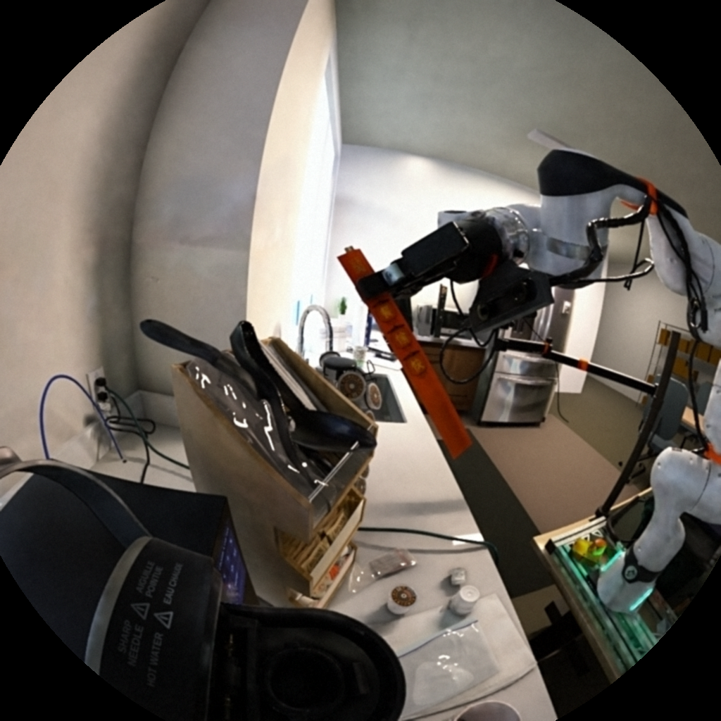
### Pick the farther one: the wooden utensil organizer at pixel 262,495 or the black serving spoon at pixel 341,432.
the black serving spoon

### Work out whether the white paper towel at pixel 414,631 or the surface at 182,392 is the more distant one.
the white paper towel at pixel 414,631

### Let me know whether the black utensils at pixel 270,383 is farther from the camera than 60 cm. Answer yes or no.
no

### Give me the range from the camera to the clear zip bag at pixel 436,662. (Unit: centimetres)
22.7 cm

